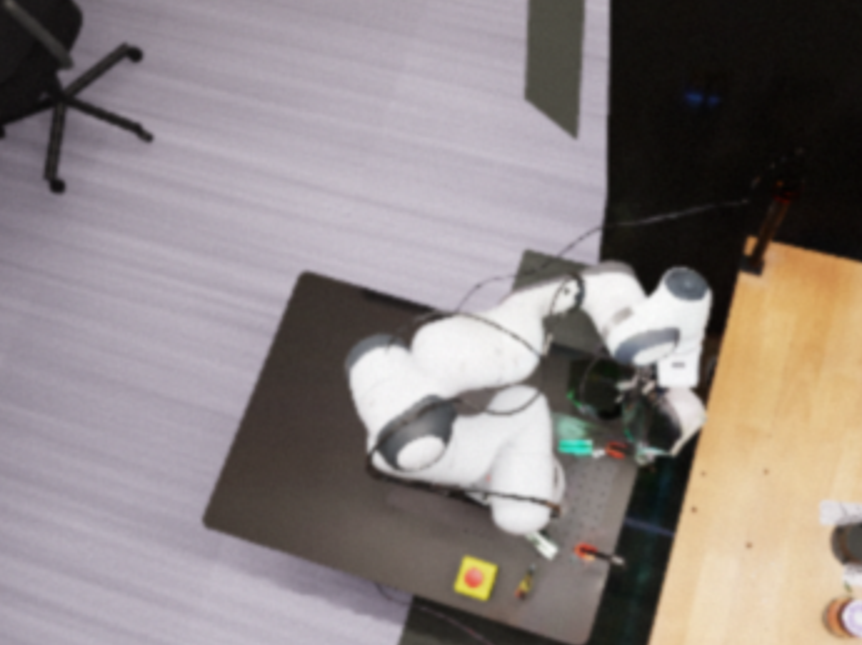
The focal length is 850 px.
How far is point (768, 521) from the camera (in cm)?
177.1
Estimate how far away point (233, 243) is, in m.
3.01
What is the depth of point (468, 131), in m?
3.06
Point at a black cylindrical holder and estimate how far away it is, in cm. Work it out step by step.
Location: (853, 528)
Opposite edges: (853, 502), (853, 585)
Size in pixels = 585 - 502 = 83 px
Physical size ≈ 16.7 cm
Distance = focal length × physical size / size in pixels = 850 × 16.7 / 83 = 171.0 cm
